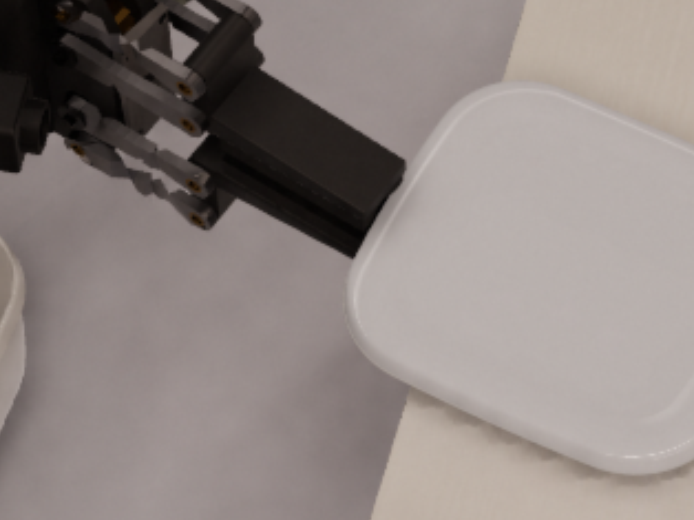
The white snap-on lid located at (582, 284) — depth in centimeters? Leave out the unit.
127
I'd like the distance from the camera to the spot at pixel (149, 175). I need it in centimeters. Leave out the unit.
133
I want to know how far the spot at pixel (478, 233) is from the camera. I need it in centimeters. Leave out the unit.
128
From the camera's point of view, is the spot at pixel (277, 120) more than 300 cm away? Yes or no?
no
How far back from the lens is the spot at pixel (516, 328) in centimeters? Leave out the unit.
126
